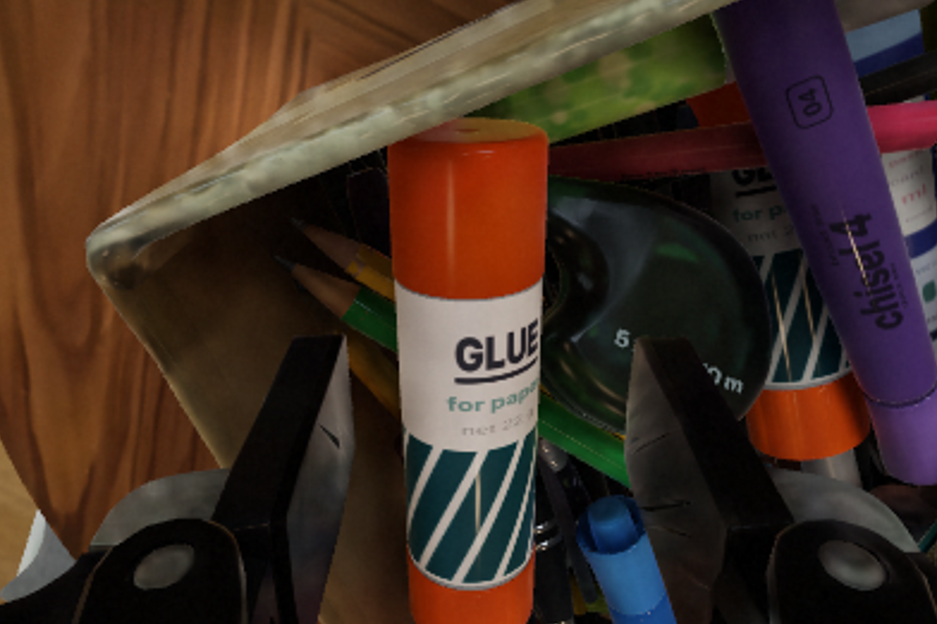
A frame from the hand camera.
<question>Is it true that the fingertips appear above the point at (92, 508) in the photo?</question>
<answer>yes</answer>
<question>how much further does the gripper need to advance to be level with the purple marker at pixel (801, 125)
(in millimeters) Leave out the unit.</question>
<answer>34</answer>
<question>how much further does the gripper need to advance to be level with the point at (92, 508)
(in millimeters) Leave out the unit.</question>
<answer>122</answer>
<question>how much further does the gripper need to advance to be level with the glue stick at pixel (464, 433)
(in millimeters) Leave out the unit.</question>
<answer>15</answer>
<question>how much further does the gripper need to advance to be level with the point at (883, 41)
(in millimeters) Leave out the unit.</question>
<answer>65</answer>
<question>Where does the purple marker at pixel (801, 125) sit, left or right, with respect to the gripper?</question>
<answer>right</answer>
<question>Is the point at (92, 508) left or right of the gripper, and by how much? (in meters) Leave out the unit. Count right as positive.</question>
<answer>-0.146</answer>
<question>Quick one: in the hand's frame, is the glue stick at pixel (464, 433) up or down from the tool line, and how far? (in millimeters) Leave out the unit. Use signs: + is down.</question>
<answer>19</answer>
